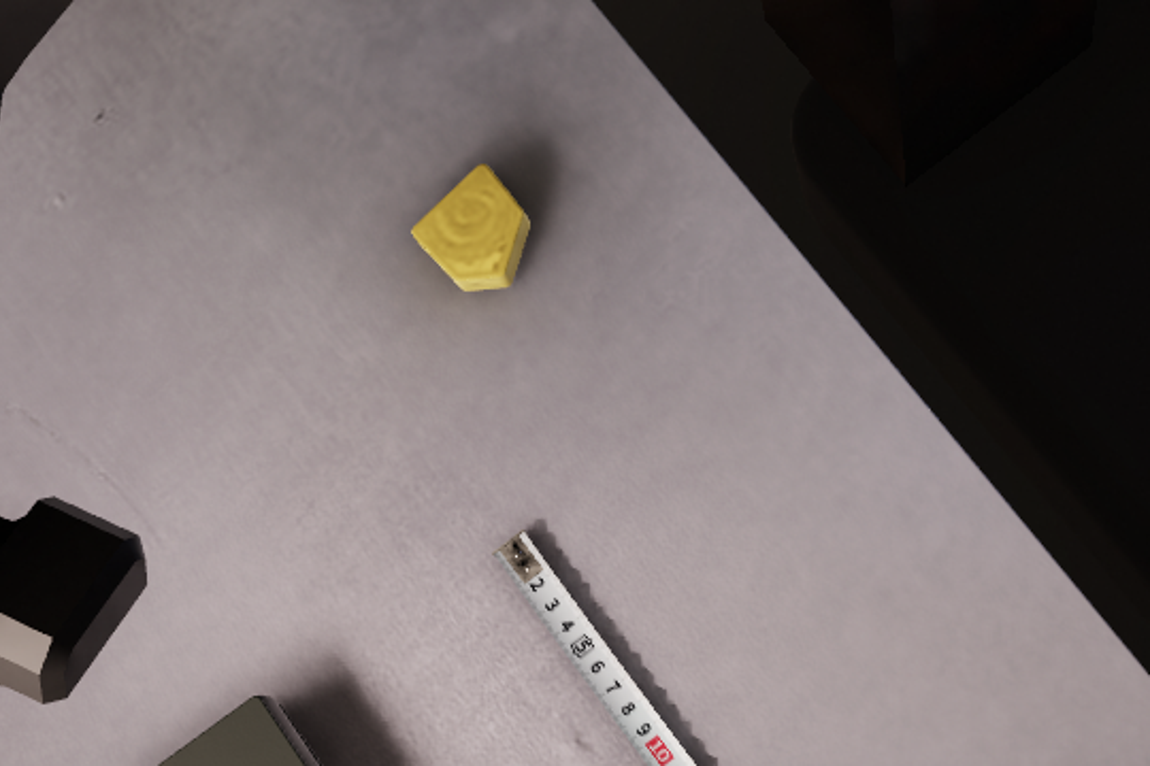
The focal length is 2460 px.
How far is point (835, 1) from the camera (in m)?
1.311
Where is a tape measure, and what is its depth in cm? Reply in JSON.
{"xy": [514, 556], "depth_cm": 96.0}
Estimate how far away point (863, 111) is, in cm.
145.2
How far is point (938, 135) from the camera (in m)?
1.443
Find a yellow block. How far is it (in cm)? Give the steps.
Position in the image: (480, 235)
Opposite edges: (445, 196), (515, 270)
Size in pixels = sqrt((515 - 445)^2 + (270 - 196)^2) = 102 px
Real size ≈ 4.1 cm
Depth = focal length * real size / size in pixels = 2460 * 4.1 / 102 = 98.9 cm
